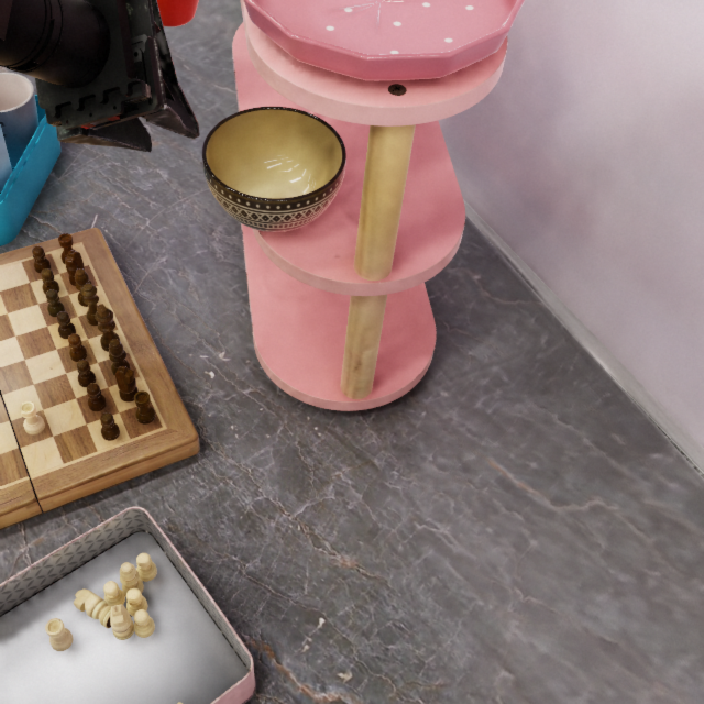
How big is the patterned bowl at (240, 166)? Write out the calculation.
Actual size ~ 10.6 cm
Edge pixels: (203, 169), (345, 169)
Size in the image = 345 - 203 = 142 px
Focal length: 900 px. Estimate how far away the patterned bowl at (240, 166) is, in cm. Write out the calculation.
Distance from the camera = focal length * actual size / size in the image = 900 * 10.6 / 142 = 67.2 cm
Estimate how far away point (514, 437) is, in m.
0.855
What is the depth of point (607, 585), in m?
0.770
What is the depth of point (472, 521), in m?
0.798
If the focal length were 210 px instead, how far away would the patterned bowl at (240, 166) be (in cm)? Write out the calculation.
Distance from the camera = focal length * actual size / size in the image = 210 * 10.6 / 142 = 15.7 cm
